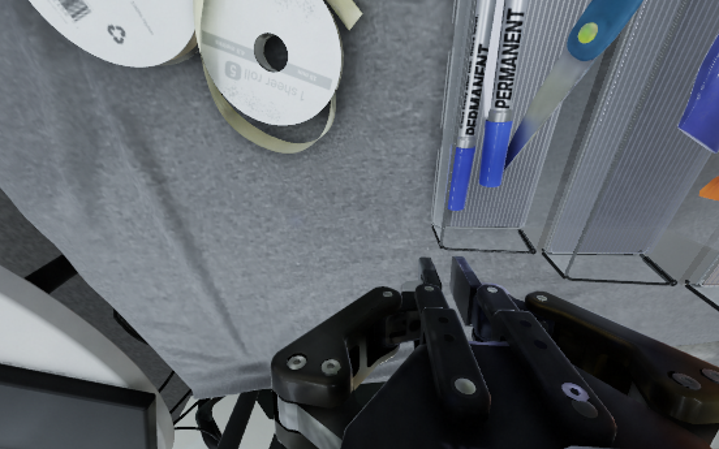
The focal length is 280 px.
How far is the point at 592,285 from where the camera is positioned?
0.863ft

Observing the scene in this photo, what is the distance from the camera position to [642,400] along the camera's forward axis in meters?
0.075

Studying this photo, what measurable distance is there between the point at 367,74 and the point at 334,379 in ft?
0.582

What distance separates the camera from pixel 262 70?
0.176 m

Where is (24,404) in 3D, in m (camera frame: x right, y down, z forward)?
(-0.465, 0.251, 0.441)

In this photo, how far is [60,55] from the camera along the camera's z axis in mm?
198

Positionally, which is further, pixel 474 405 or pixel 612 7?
pixel 612 7

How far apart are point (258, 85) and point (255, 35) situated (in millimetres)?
26

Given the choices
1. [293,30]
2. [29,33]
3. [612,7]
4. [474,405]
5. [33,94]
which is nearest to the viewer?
[474,405]

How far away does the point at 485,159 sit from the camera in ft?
0.620

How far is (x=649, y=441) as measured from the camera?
5.8 cm

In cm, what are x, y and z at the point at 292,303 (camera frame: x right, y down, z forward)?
(-6.7, 8.3, 30.6)

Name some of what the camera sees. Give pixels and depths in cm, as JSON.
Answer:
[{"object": "ribbon spool", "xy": [231, 8], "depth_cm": 16.1}]

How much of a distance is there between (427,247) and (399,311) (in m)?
0.149

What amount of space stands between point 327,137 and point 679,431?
212 millimetres

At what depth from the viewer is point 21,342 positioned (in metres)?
0.408

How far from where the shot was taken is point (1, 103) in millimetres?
222

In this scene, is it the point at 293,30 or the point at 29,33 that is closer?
the point at 293,30
